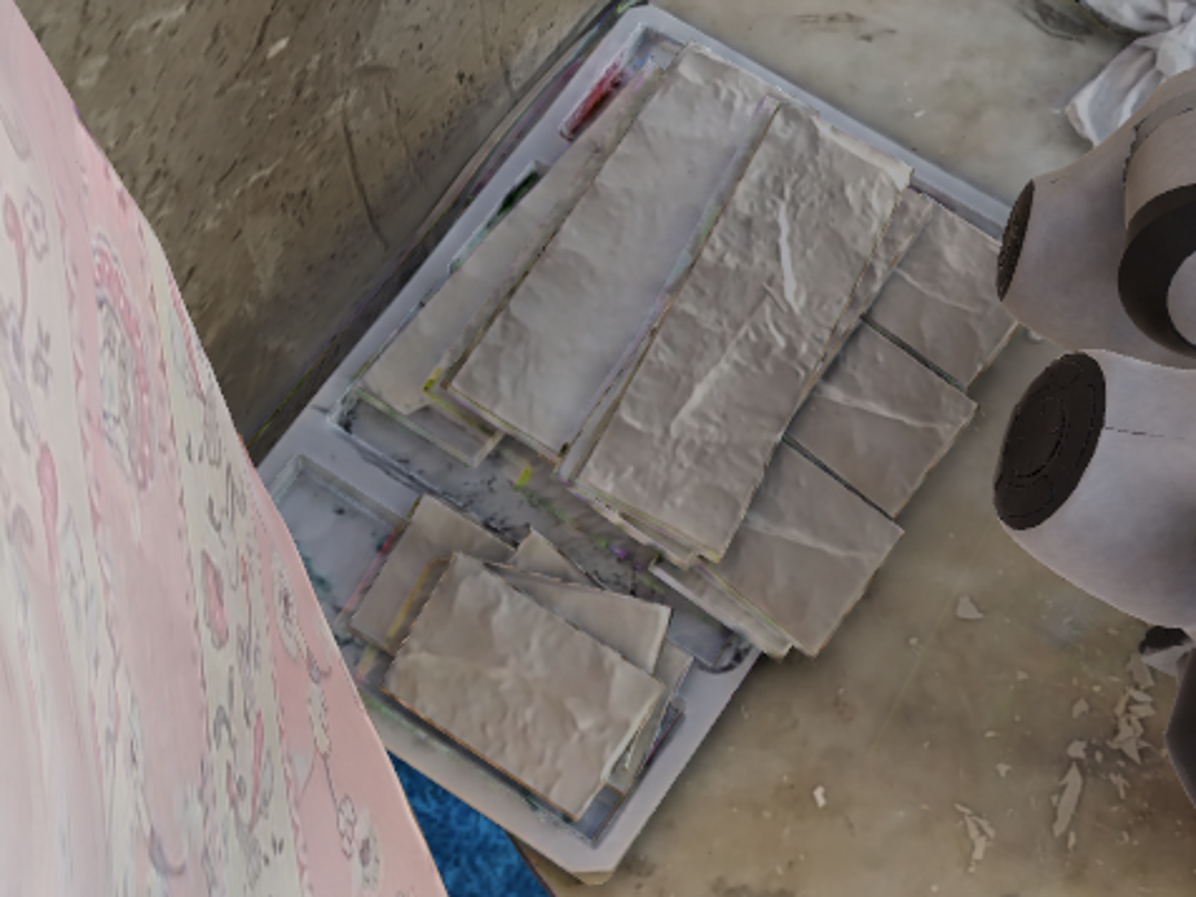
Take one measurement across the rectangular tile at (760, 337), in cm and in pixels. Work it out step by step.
Real size ≈ 10.3 cm
Endpoints: (673, 294), (818, 366)
Apparent size = √((818 - 673)² + (366 - 294)²) = 162 px
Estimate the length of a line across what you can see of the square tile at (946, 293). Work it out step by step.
Real size ≈ 9.1 cm
Endpoints: (897, 261), (1012, 338)
Apparent size = √((1012 - 897)² + (338 - 261)²) = 138 px
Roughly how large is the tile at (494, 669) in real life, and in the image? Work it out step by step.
Real size ≈ 15.0 cm
Endpoints: (417, 619), (625, 755)
Apparent size = √((625 - 417)² + (755 - 619)²) = 249 px
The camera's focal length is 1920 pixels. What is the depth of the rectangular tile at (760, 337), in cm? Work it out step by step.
Depth = focal length × real size / apparent size = 1920 × 10.3 / 162 = 122.1 cm
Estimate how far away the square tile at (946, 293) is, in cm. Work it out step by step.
Depth = focal length × real size / apparent size = 1920 × 9.1 / 138 = 126.6 cm
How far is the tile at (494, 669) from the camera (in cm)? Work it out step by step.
Depth = focal length × real size / apparent size = 1920 × 15.0 / 249 = 115.7 cm
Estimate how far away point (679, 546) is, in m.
1.182
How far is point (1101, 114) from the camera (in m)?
1.359
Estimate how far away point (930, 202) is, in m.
1.291
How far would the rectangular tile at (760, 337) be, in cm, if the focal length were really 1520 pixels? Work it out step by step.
Depth = focal length × real size / apparent size = 1520 × 10.3 / 162 = 96.6 cm
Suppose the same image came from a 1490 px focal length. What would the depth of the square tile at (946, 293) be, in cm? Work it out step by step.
Depth = focal length × real size / apparent size = 1490 × 9.1 / 138 = 98.3 cm
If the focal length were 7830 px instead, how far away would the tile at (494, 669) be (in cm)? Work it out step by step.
Depth = focal length × real size / apparent size = 7830 × 15.0 / 249 = 471.7 cm
